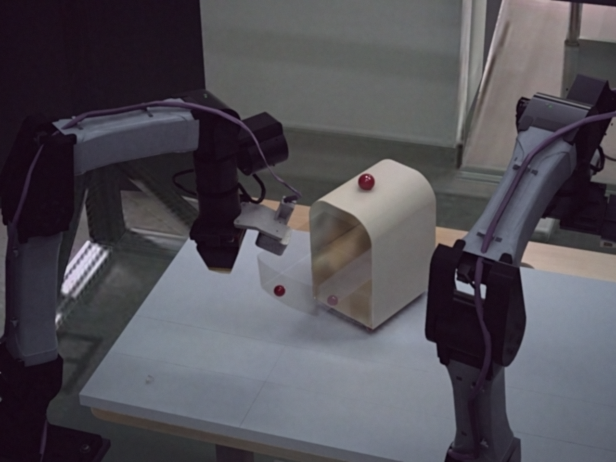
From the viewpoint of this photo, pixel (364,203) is 1.9 m away.
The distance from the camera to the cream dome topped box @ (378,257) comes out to 1.9 m.
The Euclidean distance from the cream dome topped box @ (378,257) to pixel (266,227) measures 0.2 m.
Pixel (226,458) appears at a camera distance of 2.3 m.
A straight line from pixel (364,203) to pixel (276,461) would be 0.9 m long.
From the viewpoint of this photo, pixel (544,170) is 1.4 m away.
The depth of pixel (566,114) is 1.5 m.
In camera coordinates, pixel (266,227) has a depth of 1.8 m.
